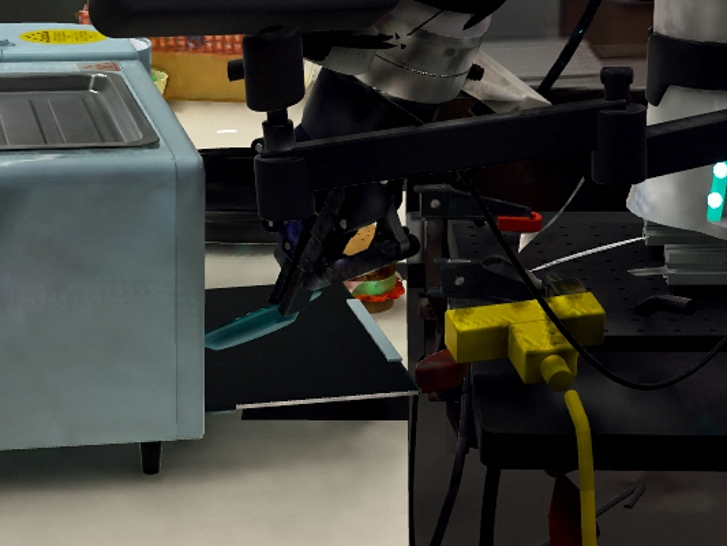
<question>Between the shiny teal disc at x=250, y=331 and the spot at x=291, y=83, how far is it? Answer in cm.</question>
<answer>24</answer>
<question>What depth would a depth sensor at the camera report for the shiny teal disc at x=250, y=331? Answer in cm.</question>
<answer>134</answer>
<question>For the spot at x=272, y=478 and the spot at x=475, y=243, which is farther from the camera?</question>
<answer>spot at x=475, y=243</answer>
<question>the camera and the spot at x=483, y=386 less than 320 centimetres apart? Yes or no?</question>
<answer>yes</answer>
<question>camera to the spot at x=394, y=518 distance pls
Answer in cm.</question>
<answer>124</answer>
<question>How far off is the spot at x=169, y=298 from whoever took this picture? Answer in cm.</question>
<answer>124</answer>
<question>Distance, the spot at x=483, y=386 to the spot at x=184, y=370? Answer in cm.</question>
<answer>27</answer>
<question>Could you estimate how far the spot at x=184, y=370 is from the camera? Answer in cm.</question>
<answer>126</answer>
